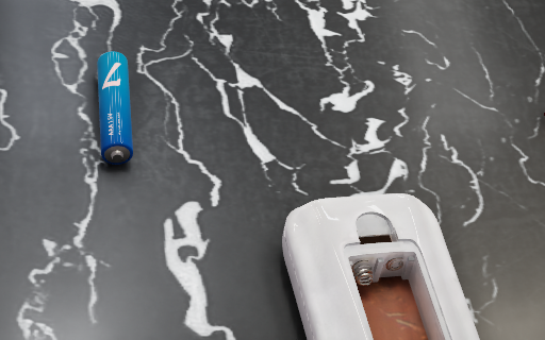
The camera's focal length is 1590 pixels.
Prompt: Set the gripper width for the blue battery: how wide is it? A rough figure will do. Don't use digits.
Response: one centimetre

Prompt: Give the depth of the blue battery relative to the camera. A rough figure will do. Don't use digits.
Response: fifty-two centimetres

